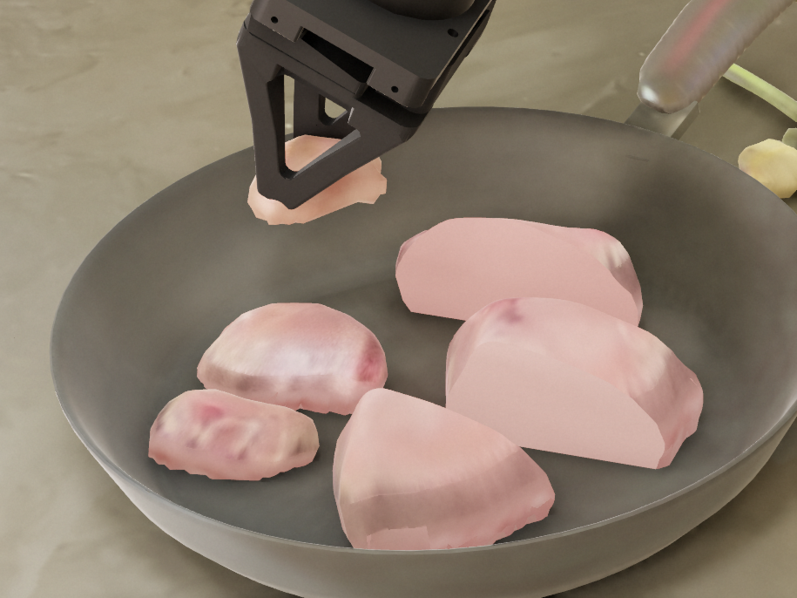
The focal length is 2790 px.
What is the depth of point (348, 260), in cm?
106.2
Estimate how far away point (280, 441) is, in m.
0.948
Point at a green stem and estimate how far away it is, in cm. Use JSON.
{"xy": [773, 98], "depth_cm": 113.1}
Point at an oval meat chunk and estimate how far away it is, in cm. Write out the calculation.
Location: (253, 432)
Opposite edges: (155, 420), (314, 457)
Apparent span = sqrt((314 - 155)**2 + (457 - 420)**2) = 163 px
Actual span ~ 5.7 cm
Depth = focal length * actual span / apparent span = 2790 * 5.7 / 163 = 97.6 cm
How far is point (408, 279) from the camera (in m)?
1.025
